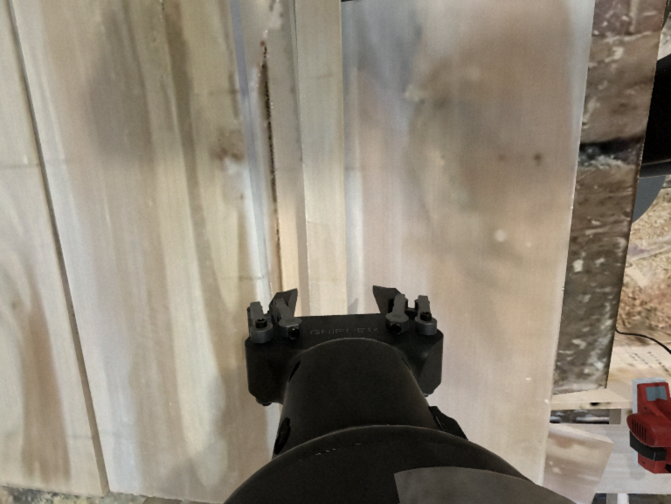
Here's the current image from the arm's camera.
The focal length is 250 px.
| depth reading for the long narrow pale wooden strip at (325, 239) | 225 millimeters. |
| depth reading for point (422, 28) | 219 millimeters. |
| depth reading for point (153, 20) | 219 millimeters. |
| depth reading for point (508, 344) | 257 millimeters. |
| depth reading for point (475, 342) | 260 millimeters. |
